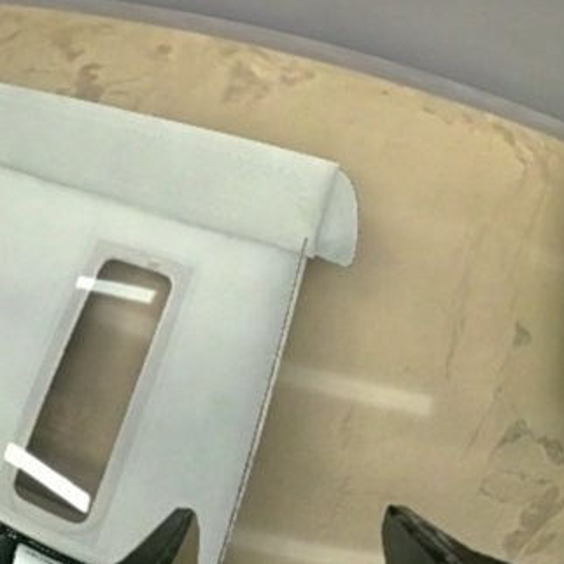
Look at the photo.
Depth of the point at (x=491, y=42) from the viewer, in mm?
276 millimeters, roughly.
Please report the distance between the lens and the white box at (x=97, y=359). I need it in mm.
Estimated at 235 millimeters.
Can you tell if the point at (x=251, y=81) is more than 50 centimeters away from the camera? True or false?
False
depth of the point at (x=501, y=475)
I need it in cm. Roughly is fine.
About 27 centimeters from the camera.
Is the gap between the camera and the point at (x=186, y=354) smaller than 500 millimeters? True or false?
True
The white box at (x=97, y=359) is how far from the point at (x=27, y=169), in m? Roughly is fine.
About 0.15 meters, straight-line.
